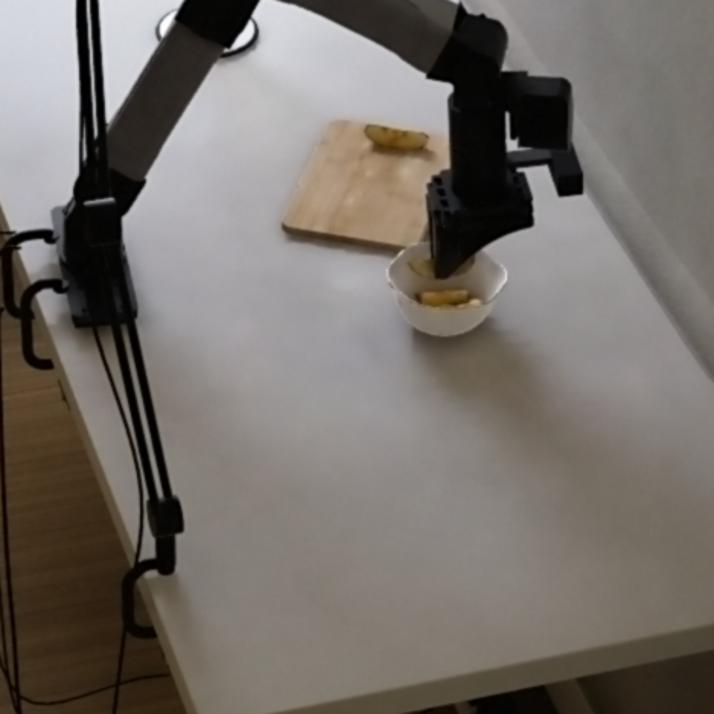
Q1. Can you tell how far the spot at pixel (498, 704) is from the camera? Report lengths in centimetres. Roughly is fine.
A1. 364

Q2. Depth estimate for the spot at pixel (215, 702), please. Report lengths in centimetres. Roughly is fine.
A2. 268

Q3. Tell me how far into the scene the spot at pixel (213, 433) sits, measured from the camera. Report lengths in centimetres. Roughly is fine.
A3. 298

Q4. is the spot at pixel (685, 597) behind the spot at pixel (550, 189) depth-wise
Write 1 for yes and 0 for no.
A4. 0

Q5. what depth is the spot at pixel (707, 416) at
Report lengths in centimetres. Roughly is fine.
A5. 302

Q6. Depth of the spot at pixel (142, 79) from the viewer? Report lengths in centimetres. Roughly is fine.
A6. 300

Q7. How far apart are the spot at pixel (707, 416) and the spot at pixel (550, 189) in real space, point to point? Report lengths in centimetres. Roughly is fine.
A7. 42

